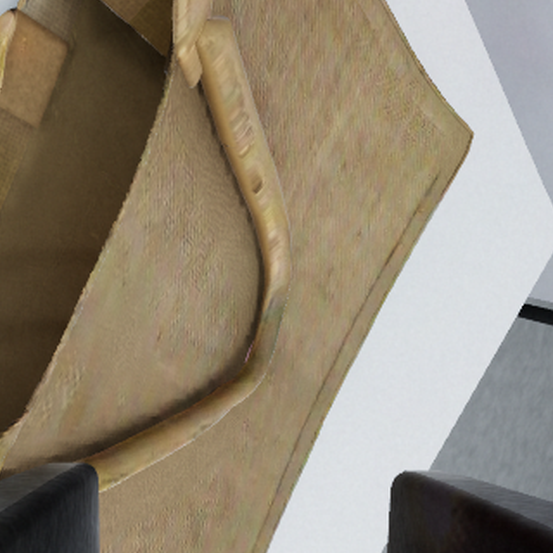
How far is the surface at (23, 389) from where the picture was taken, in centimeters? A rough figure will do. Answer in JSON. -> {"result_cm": 32}
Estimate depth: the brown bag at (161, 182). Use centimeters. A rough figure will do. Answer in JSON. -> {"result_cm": 22}
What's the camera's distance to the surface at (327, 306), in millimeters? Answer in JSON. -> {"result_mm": 399}
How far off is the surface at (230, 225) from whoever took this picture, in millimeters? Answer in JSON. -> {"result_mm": 287}
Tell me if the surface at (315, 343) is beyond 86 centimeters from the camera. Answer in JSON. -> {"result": false}
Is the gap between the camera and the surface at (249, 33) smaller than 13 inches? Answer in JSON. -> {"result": true}
